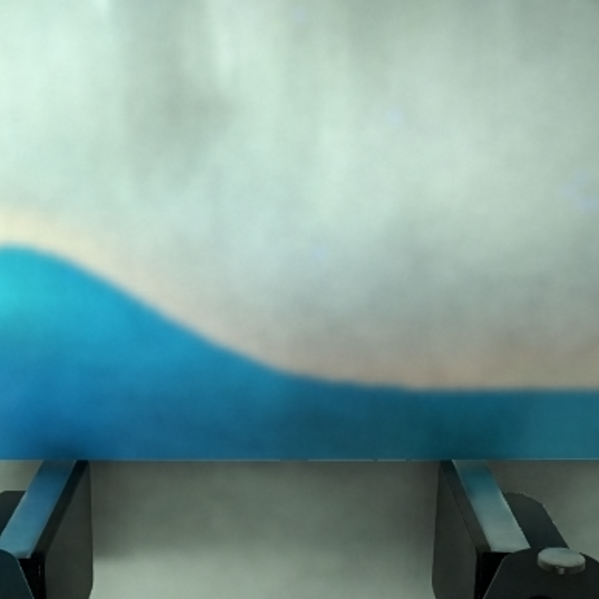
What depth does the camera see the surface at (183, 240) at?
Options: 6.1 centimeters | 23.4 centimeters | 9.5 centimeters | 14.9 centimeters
14.9 centimeters
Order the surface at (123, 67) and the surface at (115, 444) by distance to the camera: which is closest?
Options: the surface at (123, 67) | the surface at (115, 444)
the surface at (123, 67)
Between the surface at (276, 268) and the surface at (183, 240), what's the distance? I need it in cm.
1.2 centimeters
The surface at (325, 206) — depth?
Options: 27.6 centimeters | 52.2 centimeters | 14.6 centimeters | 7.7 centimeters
14.6 centimeters
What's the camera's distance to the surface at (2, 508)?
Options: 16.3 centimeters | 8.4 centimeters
16.3 centimeters
